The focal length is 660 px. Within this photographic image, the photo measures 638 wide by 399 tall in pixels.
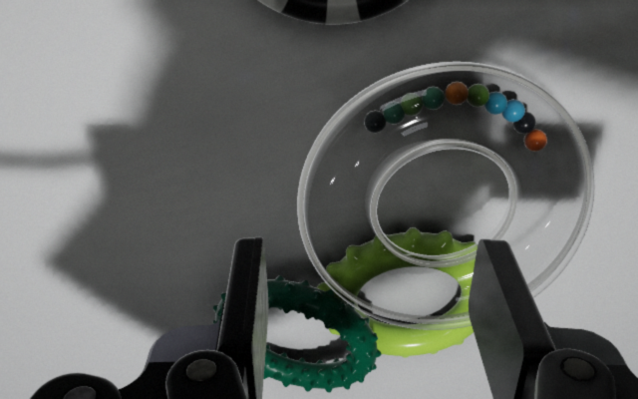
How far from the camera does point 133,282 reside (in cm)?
24.0

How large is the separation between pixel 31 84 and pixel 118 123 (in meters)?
0.03

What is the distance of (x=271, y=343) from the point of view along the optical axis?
0.26m

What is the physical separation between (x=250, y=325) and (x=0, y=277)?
0.514ft

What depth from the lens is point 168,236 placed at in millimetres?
225

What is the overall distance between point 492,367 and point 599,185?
0.10 metres

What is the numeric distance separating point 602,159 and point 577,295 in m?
0.06

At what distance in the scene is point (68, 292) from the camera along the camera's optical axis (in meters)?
0.24

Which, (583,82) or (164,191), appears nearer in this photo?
(583,82)

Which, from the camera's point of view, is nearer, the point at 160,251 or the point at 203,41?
the point at 203,41

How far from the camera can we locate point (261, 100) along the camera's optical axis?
18.9 centimetres

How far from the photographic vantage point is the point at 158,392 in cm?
11.0

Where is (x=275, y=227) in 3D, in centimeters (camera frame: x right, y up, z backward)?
(-1.5, -1.0, -22.2)

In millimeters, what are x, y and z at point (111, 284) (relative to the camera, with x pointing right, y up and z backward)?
(-76, -31, -240)

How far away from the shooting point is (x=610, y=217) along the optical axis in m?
0.22

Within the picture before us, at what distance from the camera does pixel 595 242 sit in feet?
0.74

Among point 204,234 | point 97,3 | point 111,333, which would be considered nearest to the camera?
point 97,3
